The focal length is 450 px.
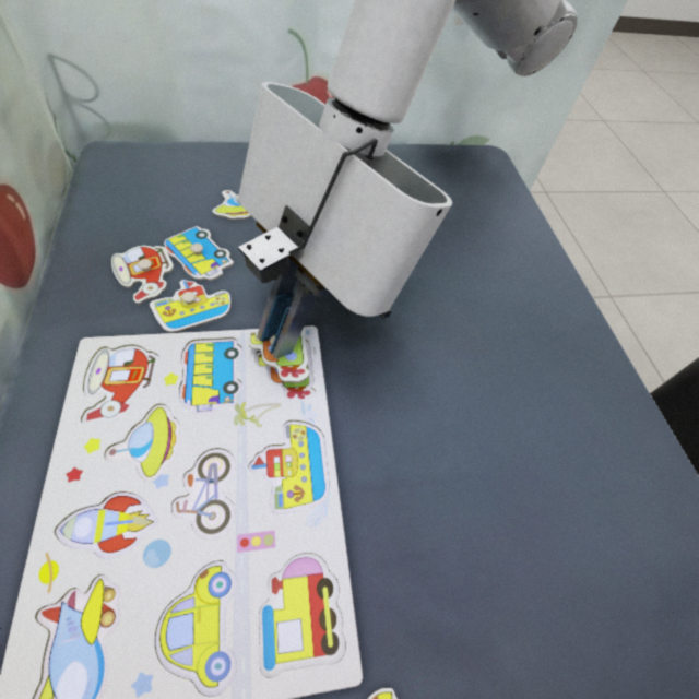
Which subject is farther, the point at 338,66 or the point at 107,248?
the point at 107,248

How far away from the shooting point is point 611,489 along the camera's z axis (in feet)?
1.304

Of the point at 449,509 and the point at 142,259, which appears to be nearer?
the point at 449,509

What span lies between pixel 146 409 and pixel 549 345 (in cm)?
40.6

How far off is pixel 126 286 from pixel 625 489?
51.7 centimetres

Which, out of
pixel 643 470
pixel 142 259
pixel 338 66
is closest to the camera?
pixel 338 66

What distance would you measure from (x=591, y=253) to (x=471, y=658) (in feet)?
5.806

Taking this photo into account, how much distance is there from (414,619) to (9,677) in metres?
0.260

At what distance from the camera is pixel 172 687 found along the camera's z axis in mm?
282

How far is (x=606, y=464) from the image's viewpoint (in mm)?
411

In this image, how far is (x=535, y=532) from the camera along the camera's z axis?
14.52 inches

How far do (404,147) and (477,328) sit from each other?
34.1 centimetres

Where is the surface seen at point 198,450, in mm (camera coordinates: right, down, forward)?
(-124, 83, 368)

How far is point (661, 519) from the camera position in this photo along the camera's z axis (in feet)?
1.269

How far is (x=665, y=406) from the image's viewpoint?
0.511 metres

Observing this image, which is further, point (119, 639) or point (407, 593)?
point (407, 593)

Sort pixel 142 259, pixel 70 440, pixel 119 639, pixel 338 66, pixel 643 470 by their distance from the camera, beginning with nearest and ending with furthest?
pixel 338 66, pixel 119 639, pixel 70 440, pixel 643 470, pixel 142 259

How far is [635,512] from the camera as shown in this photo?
38.8 centimetres

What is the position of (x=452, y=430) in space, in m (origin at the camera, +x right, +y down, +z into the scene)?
(0.095, 0.075, 0.413)

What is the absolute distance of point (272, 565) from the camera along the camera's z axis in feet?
1.071

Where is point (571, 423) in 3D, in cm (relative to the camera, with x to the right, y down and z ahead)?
(21.4, 7.1, 43.2)

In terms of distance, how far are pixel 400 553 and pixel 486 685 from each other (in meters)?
0.099

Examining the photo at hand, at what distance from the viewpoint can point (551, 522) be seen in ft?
1.230
